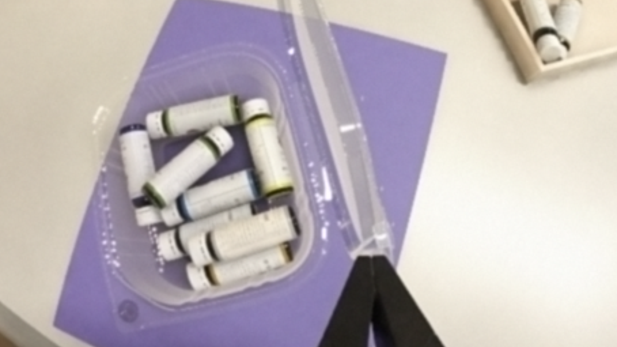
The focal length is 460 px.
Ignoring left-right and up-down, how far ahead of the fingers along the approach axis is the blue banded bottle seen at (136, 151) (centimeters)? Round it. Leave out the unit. 18
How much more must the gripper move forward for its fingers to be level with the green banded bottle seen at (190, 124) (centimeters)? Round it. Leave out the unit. 20
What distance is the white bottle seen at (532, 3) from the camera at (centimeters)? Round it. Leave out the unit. 37
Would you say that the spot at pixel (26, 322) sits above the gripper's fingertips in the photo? Nope
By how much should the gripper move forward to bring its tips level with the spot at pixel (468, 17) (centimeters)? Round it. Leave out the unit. 31
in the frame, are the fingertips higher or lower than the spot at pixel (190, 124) Lower
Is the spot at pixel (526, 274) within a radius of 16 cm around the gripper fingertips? Nope
